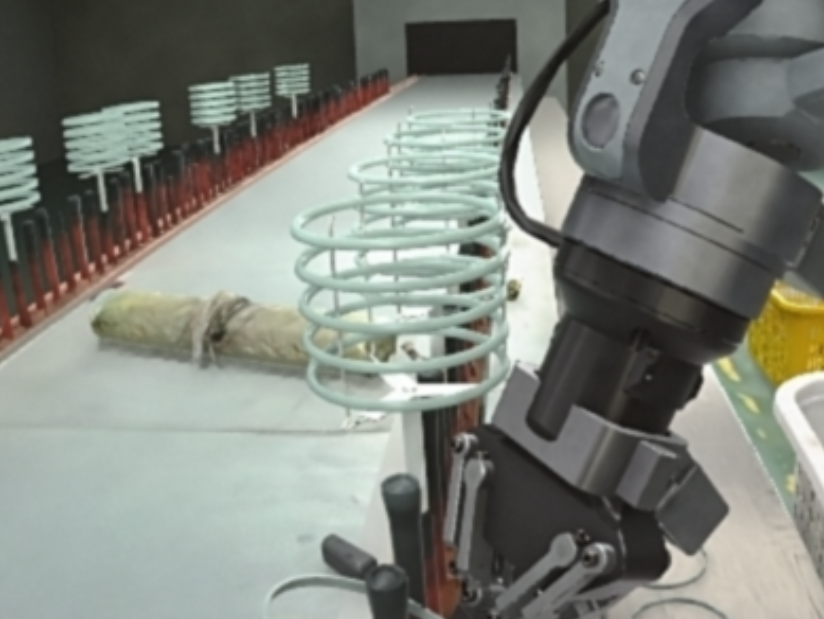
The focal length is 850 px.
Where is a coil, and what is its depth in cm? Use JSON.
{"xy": [439, 399], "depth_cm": 40.7}
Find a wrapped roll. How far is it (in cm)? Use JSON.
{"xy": [225, 310], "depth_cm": 97.3}
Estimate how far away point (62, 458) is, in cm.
77.0
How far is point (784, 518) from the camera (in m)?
0.982
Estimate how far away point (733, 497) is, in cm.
103.6
